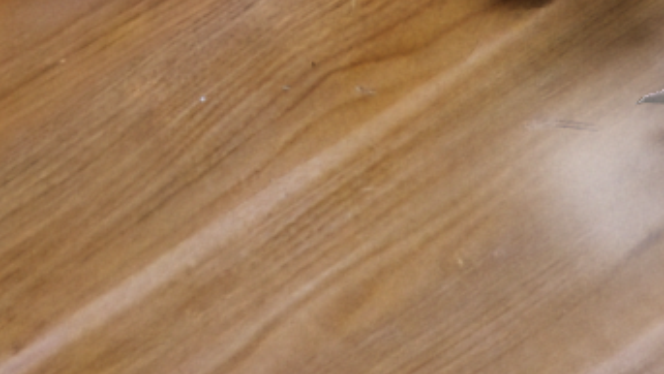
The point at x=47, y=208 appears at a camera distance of 99 centimeters.
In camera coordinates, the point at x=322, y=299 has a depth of 94 centimeters.
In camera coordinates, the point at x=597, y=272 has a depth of 91 centimeters.
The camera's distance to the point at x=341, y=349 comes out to 93 centimeters.
